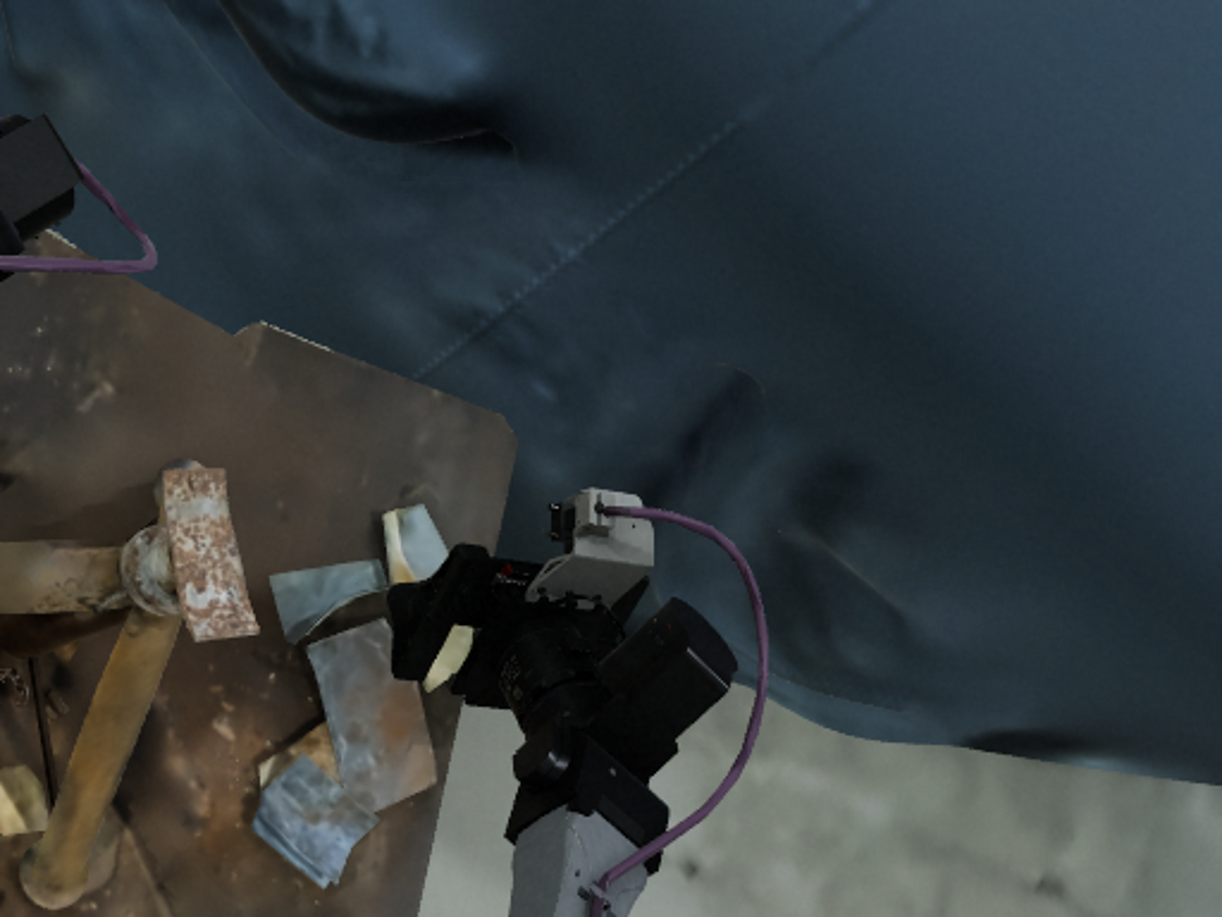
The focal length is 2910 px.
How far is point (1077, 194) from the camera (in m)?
1.750
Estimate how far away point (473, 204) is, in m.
1.900
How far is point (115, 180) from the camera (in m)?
2.101
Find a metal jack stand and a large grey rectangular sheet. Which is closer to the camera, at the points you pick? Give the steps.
Metal jack stand: pixel (36, 605), depth ≈ 154.0 cm
Large grey rectangular sheet: pixel (361, 724), depth ≈ 180.1 cm
Compare the depths: 154.0 < 180.1
Closer to the camera: metal jack stand
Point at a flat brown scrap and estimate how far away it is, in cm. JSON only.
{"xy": [323, 753], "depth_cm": 178.6}
